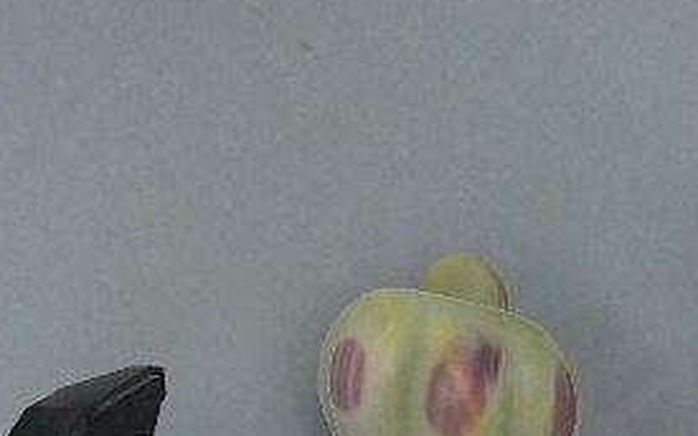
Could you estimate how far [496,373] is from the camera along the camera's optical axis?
0.674 ft

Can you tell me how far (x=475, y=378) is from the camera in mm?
203

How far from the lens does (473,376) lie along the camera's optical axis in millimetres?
203

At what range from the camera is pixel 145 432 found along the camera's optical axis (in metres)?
0.149

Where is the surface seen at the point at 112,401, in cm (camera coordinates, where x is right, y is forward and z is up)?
(-3.0, 13.5, -2.3)

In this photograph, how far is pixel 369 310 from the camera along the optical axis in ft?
0.723

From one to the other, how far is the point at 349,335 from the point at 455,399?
0.096 feet

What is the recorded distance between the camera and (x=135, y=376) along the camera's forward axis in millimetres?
148

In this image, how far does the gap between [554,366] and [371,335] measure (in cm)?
4.0

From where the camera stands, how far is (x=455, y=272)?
0.774ft

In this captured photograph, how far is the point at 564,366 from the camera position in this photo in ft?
0.720

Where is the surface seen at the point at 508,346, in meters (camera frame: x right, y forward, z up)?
(0.034, 0.214, -0.027)
